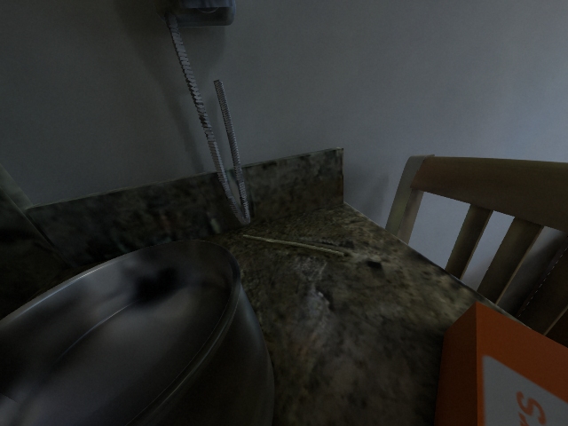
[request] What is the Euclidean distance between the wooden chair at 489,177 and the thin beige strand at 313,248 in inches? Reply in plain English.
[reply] Approximately 9.8 inches.
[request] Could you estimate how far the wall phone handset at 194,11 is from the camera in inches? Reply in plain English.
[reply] I'd estimate 7.8 inches.
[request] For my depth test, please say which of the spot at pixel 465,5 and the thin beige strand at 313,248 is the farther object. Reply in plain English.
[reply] Farther: the spot at pixel 465,5
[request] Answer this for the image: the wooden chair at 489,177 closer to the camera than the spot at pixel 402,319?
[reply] no
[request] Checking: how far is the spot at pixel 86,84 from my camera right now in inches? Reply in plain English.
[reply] Estimated at 9.2 inches.
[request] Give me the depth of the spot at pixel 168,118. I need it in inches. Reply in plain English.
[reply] It's about 10.5 inches away.
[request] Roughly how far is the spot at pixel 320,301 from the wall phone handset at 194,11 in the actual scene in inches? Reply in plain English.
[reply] Straight line: 12.7 inches.
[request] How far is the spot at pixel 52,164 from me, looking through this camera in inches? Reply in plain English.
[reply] 10.1 inches from the camera.
